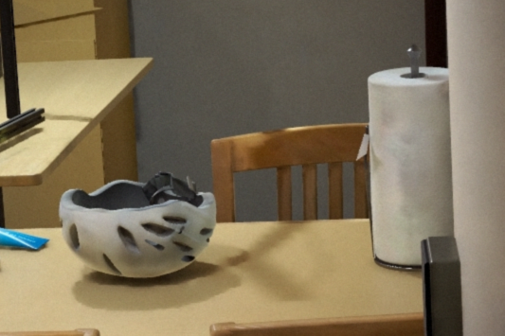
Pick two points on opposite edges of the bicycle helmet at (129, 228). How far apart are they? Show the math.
True span ≈ 23.1 cm
Opposite edges: (64, 241), (215, 213)
Span in pixels = √((215 - 64)² + (241 - 213)²) = 154 px
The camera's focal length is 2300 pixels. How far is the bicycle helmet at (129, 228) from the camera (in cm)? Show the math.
Distance = focal length · true span / span in pixels = 2300 · 23.1 / 154 = 345.0 cm
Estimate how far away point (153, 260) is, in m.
3.393
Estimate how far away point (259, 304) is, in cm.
329.5
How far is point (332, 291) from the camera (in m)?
3.340
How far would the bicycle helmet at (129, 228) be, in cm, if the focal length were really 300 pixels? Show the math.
Distance = focal length · true span / span in pixels = 300 · 23.1 / 154 = 45.0 cm
